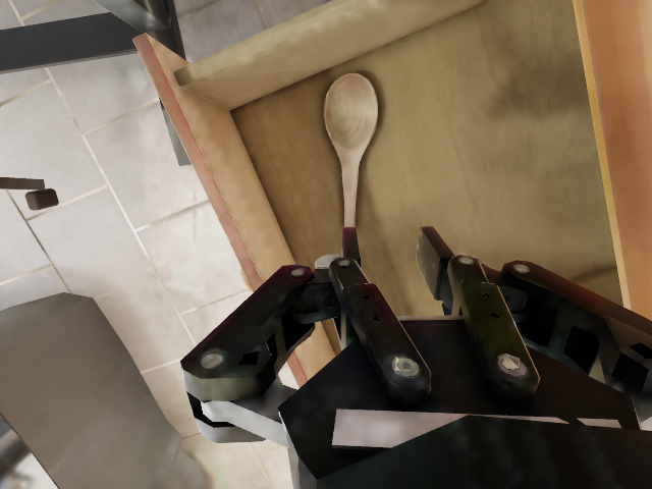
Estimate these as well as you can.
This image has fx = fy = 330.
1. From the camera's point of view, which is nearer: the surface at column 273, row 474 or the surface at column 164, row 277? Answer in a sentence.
For the surface at column 273, row 474 versus the surface at column 164, row 277, closer to the camera is the surface at column 164, row 277.
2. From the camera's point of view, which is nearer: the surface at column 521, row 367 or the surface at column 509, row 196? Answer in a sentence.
For the surface at column 521, row 367 versus the surface at column 509, row 196, closer to the camera is the surface at column 521, row 367.
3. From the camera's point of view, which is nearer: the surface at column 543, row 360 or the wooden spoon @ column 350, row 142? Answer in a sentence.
For the surface at column 543, row 360 versus the wooden spoon @ column 350, row 142, closer to the camera is the surface at column 543, row 360.
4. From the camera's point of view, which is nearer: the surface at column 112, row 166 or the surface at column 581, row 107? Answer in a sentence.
For the surface at column 112, row 166 versus the surface at column 581, row 107, closer to the camera is the surface at column 581, row 107.
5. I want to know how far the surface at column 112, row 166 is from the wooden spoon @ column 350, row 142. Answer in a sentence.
distance from the surface at column 112, row 166 to the wooden spoon @ column 350, row 142 is roughly 93.7 cm
